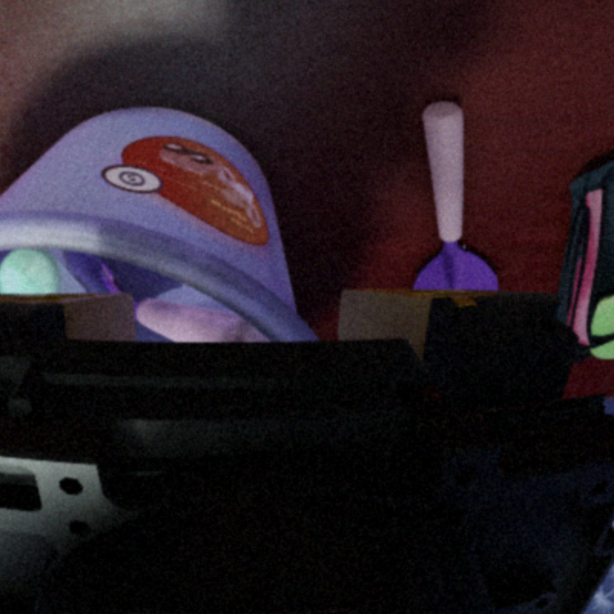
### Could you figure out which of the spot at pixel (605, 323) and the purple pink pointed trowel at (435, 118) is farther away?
The spot at pixel (605, 323).

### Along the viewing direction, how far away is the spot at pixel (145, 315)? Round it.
Approximately 29cm.

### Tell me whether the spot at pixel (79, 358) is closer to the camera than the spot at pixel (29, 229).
Yes.

